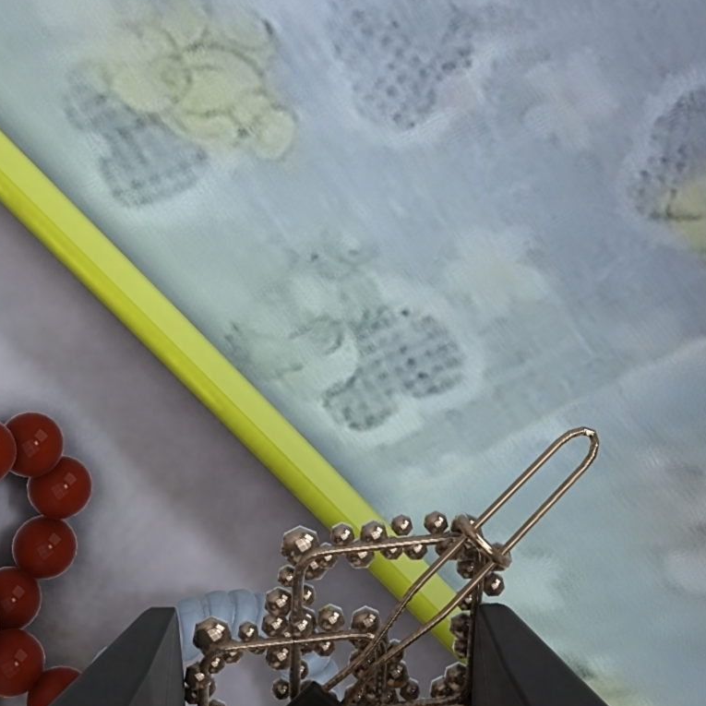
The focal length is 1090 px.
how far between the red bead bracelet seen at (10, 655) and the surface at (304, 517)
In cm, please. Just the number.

5.3

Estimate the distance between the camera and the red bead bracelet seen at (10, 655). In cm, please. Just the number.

16.9

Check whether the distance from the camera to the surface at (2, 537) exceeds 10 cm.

Yes

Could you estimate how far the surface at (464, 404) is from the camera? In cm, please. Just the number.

18.8

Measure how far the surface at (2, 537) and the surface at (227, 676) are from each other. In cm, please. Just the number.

4.7

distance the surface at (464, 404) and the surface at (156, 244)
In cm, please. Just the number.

5.9

